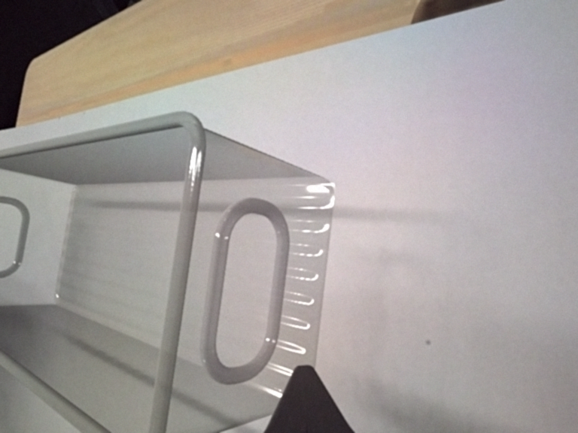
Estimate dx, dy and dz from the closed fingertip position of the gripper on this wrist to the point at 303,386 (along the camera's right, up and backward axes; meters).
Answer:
(-0.001, 0.007, 0.017)

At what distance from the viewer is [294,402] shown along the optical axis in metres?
0.08

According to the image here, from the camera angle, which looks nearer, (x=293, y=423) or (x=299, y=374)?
(x=293, y=423)

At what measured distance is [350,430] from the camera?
0.07 metres

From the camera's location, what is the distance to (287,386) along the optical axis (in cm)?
9.3

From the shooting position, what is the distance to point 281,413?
0.259 feet

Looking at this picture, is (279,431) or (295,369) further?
(295,369)

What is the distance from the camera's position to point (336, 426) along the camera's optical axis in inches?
2.89

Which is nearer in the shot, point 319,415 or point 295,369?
point 319,415

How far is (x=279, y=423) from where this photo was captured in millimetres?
75

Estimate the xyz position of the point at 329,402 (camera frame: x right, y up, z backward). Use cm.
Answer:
(0.8, -3.7, -8.3)

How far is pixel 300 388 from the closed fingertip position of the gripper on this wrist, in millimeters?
20

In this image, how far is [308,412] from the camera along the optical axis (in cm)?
7.9

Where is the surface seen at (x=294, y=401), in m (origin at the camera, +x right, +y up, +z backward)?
(0.001, -0.037, -0.084)

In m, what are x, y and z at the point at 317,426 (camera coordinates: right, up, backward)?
(0.005, -0.037, -0.074)

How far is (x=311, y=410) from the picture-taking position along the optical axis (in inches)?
3.15

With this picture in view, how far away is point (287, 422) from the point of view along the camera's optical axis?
76mm

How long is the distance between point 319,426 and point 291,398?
1.3cm
